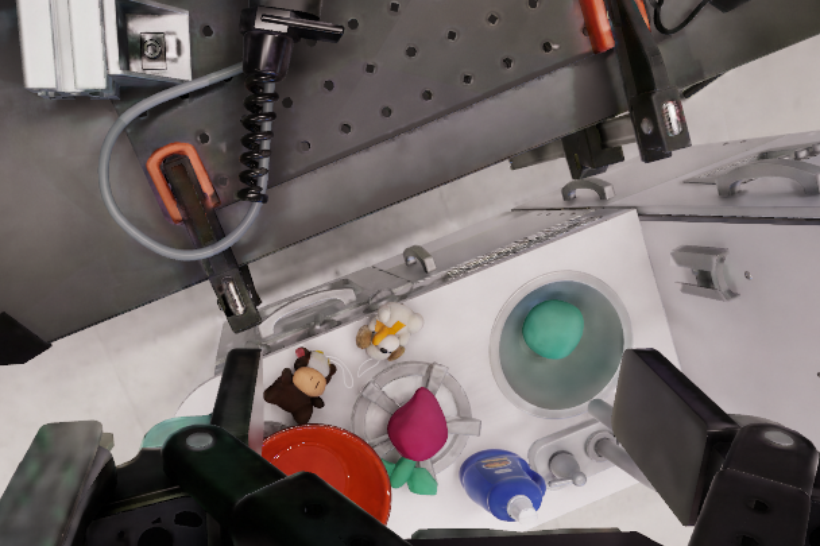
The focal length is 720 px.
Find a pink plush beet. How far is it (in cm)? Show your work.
Position in the image: (417, 415)
Edge pixels: (387, 434), (443, 445)
Size in pixels = √((443 - 387)² + (445 - 434)²) = 57 px
Physical size ≈ 5.8 cm
Distance = focal length × physical size / size in pixels = 720 × 5.8 / 57 = 73.3 cm
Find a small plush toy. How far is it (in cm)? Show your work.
Position in the image: (390, 341)
Edge pixels: (367, 325), (400, 355)
Size in pixels = √((400 - 367)² + (355 - 325)²) = 45 px
Physical size ≈ 4.7 cm
Distance = focal length × physical size / size in pixels = 720 × 4.7 / 45 = 75.2 cm
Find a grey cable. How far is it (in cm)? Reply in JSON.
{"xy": [239, 68], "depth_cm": 38.5}
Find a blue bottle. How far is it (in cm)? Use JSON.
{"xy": [501, 483], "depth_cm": 71.3}
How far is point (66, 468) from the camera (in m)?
0.102
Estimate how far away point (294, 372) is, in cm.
72.4
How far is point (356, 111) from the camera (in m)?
0.409
